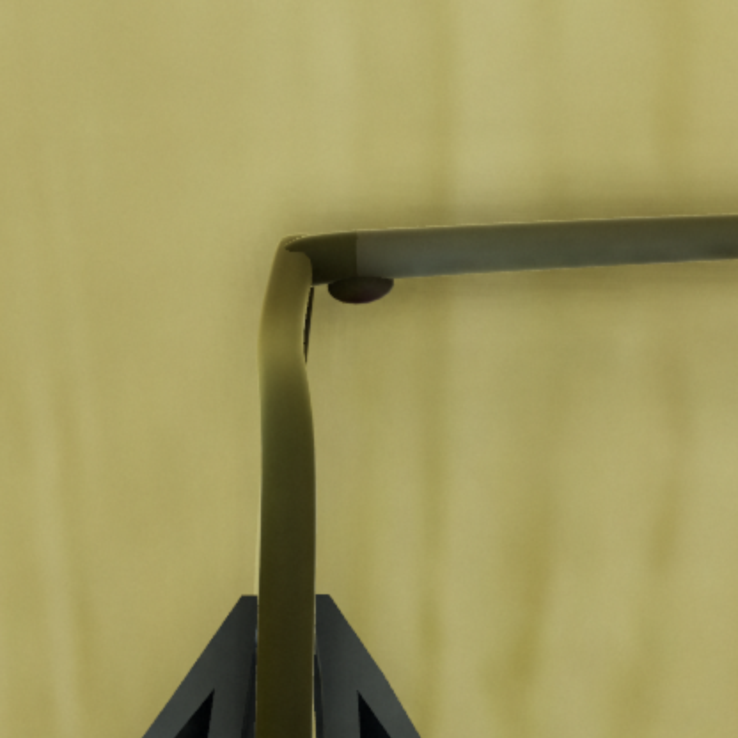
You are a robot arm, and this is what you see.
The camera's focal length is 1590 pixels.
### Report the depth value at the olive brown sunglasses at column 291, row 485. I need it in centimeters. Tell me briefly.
I'd say 10.2 centimetres.

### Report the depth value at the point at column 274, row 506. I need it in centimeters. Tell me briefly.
I'd say 10.1 centimetres.

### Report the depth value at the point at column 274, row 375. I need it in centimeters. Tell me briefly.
I'd say 11.0 centimetres.

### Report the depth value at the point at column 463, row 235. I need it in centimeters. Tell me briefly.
I'd say 13.7 centimetres.

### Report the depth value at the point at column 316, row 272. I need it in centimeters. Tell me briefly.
I'd say 13.8 centimetres.

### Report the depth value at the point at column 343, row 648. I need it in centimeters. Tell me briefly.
I'd say 11.1 centimetres.

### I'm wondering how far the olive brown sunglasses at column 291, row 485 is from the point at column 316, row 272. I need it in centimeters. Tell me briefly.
Estimated: 4.0 centimetres.

